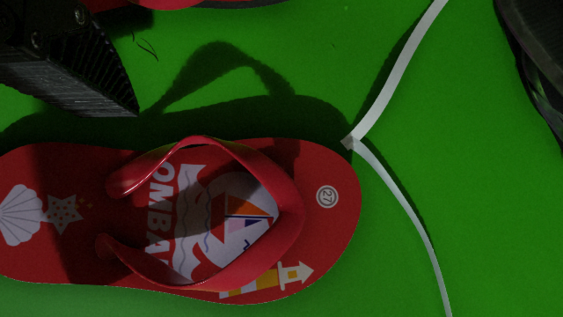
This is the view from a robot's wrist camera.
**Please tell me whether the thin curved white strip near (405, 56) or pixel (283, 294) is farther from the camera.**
the thin curved white strip near (405, 56)

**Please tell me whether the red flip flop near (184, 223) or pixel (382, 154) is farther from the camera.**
pixel (382, 154)

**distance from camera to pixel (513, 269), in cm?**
25.9 cm.

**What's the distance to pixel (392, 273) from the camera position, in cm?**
About 24.1 cm from the camera.

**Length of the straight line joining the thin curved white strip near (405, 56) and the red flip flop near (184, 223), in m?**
Roughly 0.153 m in a straight line.

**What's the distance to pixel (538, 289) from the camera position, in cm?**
It's roughly 26.1 cm from the lens.

